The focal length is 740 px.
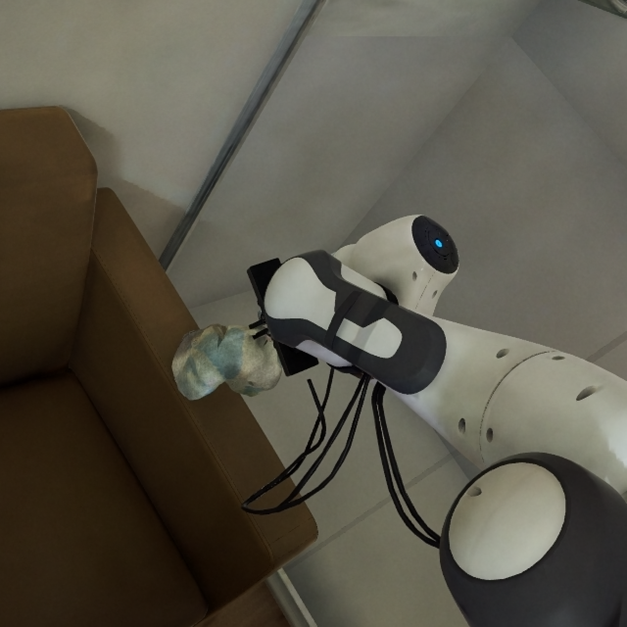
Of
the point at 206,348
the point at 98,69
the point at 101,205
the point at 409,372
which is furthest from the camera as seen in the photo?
the point at 101,205

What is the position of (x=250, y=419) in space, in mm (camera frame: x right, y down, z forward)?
(-100, 168, 1171)

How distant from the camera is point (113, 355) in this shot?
1.25 meters

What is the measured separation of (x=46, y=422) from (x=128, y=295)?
10.92 inches

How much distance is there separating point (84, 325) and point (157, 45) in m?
0.49

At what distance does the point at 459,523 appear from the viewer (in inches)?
15.57

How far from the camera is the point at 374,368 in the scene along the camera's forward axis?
59.1cm

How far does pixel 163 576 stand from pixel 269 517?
252 mm

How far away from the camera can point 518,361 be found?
531mm

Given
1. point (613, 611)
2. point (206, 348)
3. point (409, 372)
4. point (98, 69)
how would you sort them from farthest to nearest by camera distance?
point (98, 69), point (206, 348), point (409, 372), point (613, 611)

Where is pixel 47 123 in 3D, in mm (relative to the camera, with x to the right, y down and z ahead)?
(-392, -280, 1093)

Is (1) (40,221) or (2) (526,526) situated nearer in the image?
(2) (526,526)

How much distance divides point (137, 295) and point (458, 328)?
2.424ft

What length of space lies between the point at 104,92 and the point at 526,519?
40.15 inches

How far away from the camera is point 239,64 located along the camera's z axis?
1308 mm

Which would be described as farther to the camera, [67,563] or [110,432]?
[110,432]

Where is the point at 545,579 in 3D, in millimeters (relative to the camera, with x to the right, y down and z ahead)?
(109, 125, 350)

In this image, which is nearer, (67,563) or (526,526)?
(526,526)

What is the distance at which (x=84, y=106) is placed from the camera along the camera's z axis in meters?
1.17

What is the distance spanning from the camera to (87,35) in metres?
1.05

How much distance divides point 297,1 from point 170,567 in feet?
3.19

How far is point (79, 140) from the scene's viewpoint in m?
1.11

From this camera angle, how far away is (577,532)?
0.35 meters
